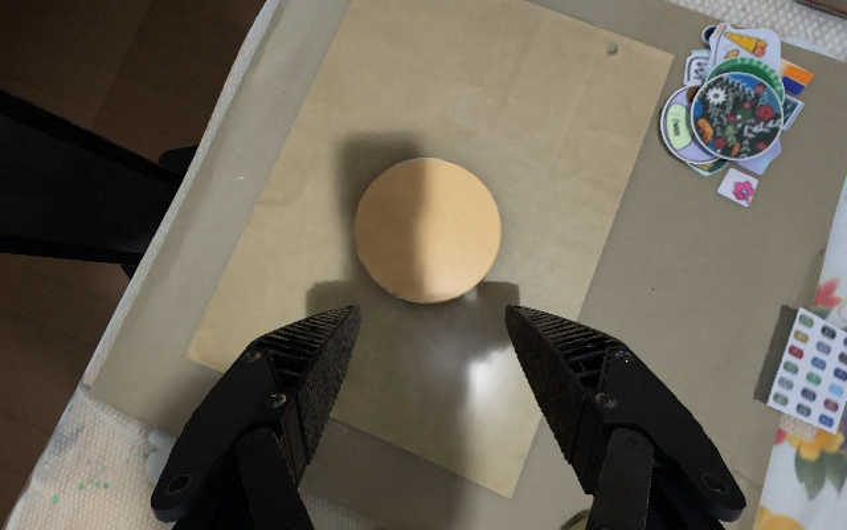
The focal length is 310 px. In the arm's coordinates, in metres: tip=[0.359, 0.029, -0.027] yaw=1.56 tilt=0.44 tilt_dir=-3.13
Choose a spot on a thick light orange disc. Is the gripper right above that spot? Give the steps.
Thick light orange disc: pixel (437, 216)
Spot straight below the gripper: (431, 303)
Error right in the image ≈ 0.003 m
Error up in the image ≈ 0.053 m
Image right, in the arm's axes = (cos(yaw), sin(yaw)) = (cos(1.56), sin(1.56)) = (0.011, 1.000)
Image up, in the arm's axes = (-sin(yaw), cos(yaw)) = (-1.000, 0.011)
Move = error right * image right + error up * image up = 0.003 * (0.011, 1.000) + 0.053 * (-1.000, 0.011) = (-0.053, 0.004) m
Target = tip + move = (0.359, 0.029) + (-0.053, 0.004) = (0.306, 0.033) m
Length of the move = sqrt((-0.053)^2 + 0.004^2) = 0.053 m
Lined up (within 0.02 m)? 0.053 >= 0.02, so no
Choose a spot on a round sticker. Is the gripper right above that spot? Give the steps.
Round sticker: pixel (751, 122)
Spot straight below the gripper: (431, 303)
Error right in the image ≈ 0.215 m
Error up in the image ≈ 0.120 m
Image right, in the arm's axes = (cos(yaw), sin(yaw)) = (cos(1.56), sin(1.56)) = (0.011, 1.000)
Image up, in the arm's axes = (-sin(yaw), cos(yaw)) = (-1.000, 0.011)
Move = error right * image right + error up * image up = 0.215 * (0.011, 1.000) + 0.120 * (-1.000, 0.011) = (-0.118, 0.216) m
Target = tip + move = (0.359, 0.029) + (-0.118, 0.216) = (0.241, 0.245) m
Length of the move = sqrt((-0.118)^2 + 0.216^2) = 0.246 m
Lined up (within 0.02 m)? 0.246 >= 0.02, so no
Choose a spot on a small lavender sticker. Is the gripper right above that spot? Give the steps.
Small lavender sticker: pixel (760, 162)
Spot straight below the gripper: (431, 303)
Error right in the image ≈ 0.226 m
Error up in the image ≈ 0.095 m
Image right, in the arm's axes = (cos(yaw), sin(yaw)) = (cos(1.56), sin(1.56)) = (0.011, 1.000)
Image up, in the arm's axes = (-sin(yaw), cos(yaw)) = (-1.000, 0.011)
Move = error right * image right + error up * image up = 0.226 * (0.011, 1.000) + 0.095 * (-1.000, 0.011) = (-0.093, 0.227) m
Target = tip + move = (0.359, 0.029) + (-0.093, 0.227) = (0.266, 0.256) m
Length of the move = sqrt((-0.093)^2 + 0.227^2) = 0.245 m
Lined up (within 0.02 m)? 0.245 >= 0.02, so no
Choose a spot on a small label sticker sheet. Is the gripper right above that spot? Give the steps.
Small label sticker sheet: pixel (823, 382)
Spot straight below the gripper: (431, 303)
Error right in the image ≈ 0.253 m
Error up in the image ≈ -0.051 m
Image right, in the arm's axes = (cos(yaw), sin(yaw)) = (cos(1.56), sin(1.56)) = (0.011, 1.000)
Image up, in the arm's axes = (-sin(yaw), cos(yaw)) = (-1.000, 0.011)
Move = error right * image right + error up * image up = 0.253 * (0.011, 1.000) + (-0.051) * (-1.000, 0.011) = (0.054, 0.252) m
Target = tip + move = (0.359, 0.029) + (0.054, 0.252) = (0.413, 0.281) m
Length of the move = sqrt(0.054^2 + 0.252^2) = 0.258 m
Lined up (within 0.02 m)? 0.258 >= 0.02, so no
